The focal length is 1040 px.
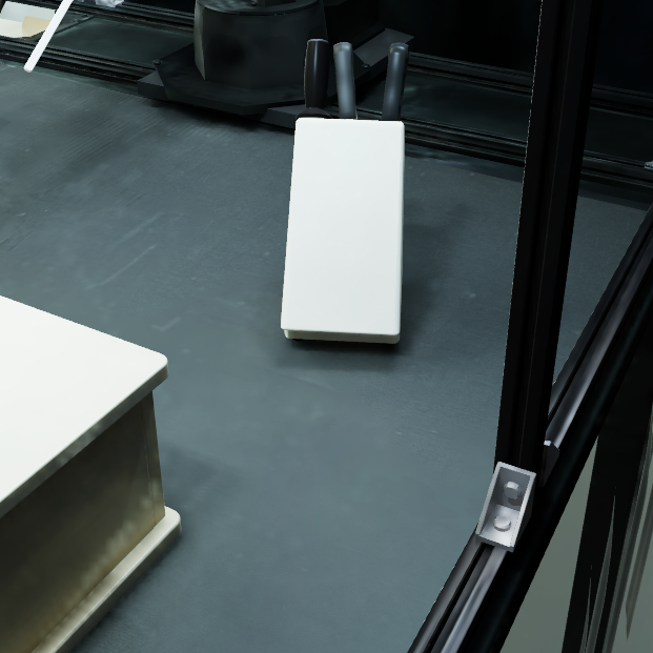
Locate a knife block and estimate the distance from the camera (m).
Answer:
[347, 196], 0.657 m

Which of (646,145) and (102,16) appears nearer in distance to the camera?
(646,145)

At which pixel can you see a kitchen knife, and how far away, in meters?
(342, 57), 0.666 meters

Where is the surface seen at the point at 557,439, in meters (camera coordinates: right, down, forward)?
(0.128, 0.062, 0.579)

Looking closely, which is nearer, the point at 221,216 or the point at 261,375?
the point at 261,375

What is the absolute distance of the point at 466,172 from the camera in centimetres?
90.0

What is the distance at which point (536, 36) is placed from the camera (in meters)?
1.041

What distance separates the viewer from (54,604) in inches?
18.77

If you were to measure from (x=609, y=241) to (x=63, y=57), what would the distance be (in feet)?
2.039

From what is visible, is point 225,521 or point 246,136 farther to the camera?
point 246,136

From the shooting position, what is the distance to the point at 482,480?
1.900 ft

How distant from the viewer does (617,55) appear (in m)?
1.013

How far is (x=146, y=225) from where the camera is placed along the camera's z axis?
0.823 metres

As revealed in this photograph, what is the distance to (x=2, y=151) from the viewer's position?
3.079 ft

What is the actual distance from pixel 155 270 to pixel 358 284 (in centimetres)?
18.2

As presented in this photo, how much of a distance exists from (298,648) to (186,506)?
11.1 centimetres

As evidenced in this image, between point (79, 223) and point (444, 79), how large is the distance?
0.451 metres

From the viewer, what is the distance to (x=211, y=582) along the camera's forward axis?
1.706 feet

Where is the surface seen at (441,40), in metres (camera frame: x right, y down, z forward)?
(0.124, -0.309, 1.109)
